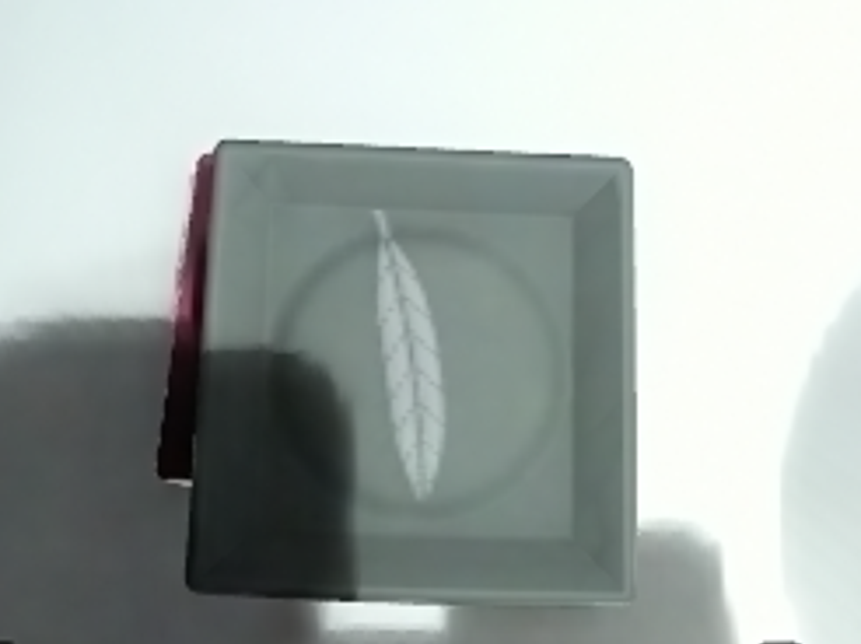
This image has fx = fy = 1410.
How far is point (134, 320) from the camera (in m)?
0.28
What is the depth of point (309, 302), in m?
0.18
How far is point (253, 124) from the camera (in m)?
0.30
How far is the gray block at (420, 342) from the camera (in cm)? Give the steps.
Actual span ≈ 5.6 cm
Opposite edges: (409, 605), (429, 147)
Apparent span = √((429 − 409)² + (605 − 147)²) = 458 px
Depth = focal length × actual span ÷ apparent span = 1410 × 5.6 ÷ 458 = 17.2 cm
